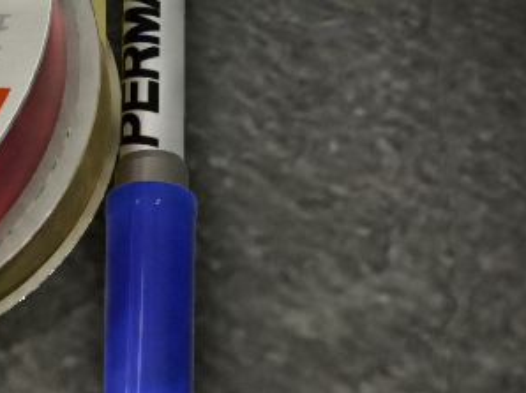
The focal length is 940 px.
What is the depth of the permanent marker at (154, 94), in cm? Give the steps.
Physical span ≈ 1.2 cm
Edges: (121, 94), (183, 94)
Apparent span = 183 - 121 = 62 px
Depth = focal length × physical span / apparent span = 940 × 1.2 / 62 = 18.2 cm
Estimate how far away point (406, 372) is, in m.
0.170
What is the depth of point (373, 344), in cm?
17.3
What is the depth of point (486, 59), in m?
0.188
